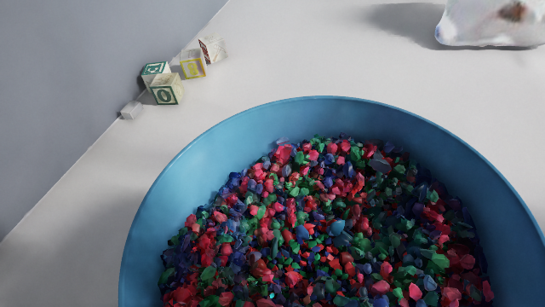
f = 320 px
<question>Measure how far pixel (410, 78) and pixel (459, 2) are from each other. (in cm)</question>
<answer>About 12.8 cm</answer>
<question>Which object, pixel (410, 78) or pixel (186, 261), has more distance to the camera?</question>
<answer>Pixel (410, 78)</answer>
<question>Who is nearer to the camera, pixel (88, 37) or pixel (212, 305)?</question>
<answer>Pixel (212, 305)</answer>
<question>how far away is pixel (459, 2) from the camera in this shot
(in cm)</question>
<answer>About 41.5 cm</answer>
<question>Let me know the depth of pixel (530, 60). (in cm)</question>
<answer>About 39.6 cm</answer>
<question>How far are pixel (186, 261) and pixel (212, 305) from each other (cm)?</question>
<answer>About 2.8 cm</answer>
